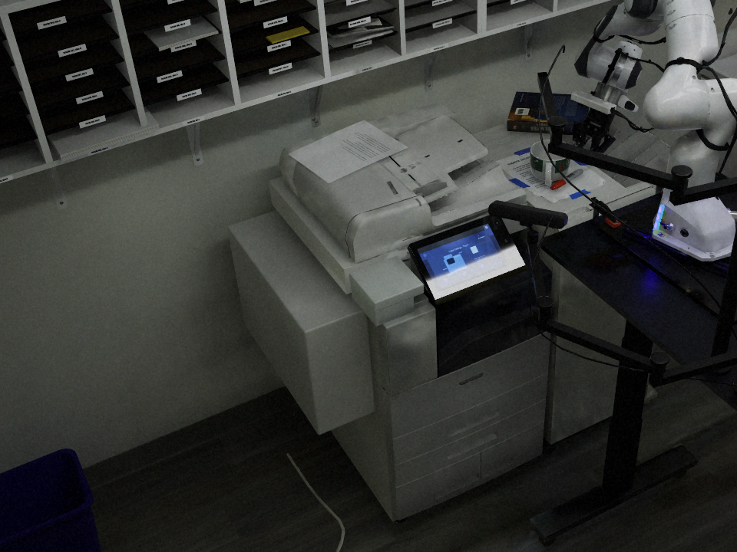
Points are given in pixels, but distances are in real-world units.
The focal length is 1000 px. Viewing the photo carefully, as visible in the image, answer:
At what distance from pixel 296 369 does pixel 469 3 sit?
1.15 meters

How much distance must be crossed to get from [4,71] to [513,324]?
1.50m

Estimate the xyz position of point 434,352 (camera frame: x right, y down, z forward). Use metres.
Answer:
(0.180, 0.210, 2.757)

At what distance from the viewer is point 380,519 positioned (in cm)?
326.7

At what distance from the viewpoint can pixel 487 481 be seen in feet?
10.57

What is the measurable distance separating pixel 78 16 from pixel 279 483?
1750 mm

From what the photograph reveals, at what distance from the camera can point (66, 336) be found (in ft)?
10.16

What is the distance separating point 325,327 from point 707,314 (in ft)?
3.16

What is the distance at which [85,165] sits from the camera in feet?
9.29

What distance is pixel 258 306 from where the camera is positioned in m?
3.02

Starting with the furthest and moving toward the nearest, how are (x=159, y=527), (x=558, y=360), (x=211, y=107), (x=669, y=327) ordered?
(x=159, y=527) > (x=558, y=360) > (x=211, y=107) > (x=669, y=327)

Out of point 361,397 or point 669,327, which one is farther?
point 361,397

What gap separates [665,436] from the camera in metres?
3.46

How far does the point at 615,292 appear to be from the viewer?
2.35 metres

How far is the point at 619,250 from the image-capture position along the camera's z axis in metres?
2.48

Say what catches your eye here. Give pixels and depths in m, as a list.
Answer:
- white paper (331, 157): 2.846 m

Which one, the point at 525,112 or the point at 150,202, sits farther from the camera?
the point at 525,112

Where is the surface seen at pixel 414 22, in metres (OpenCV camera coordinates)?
(0.129, -0.704, 2.782)
